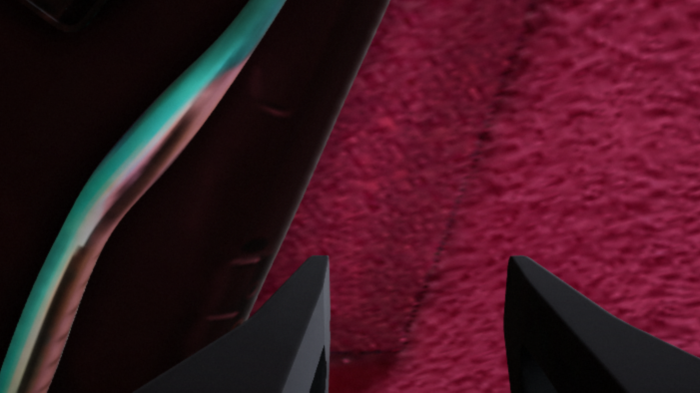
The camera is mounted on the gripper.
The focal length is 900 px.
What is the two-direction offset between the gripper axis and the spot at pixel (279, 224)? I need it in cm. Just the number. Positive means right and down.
[-2.8, 2.6]

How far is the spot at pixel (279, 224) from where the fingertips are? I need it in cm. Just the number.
7.1

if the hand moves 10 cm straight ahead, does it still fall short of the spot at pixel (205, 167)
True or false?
false

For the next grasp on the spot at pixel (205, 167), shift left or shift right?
left

